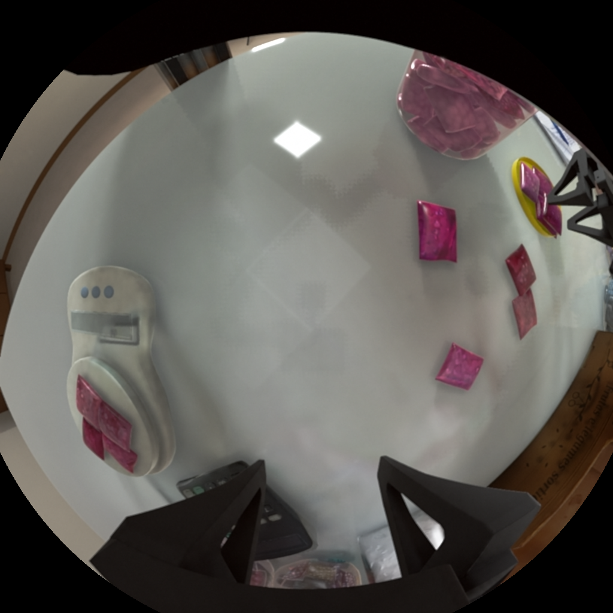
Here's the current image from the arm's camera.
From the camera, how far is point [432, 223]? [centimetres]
17.2 centimetres.
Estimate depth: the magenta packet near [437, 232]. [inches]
The camera is 6.8 inches from the magenta packet near [437, 232].
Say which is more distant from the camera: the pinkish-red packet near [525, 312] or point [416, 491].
The pinkish-red packet near [525, 312] is more distant.
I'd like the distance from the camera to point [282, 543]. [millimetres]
Somewhere near 172 millimetres.
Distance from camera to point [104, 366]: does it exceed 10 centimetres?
yes
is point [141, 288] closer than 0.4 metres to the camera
yes
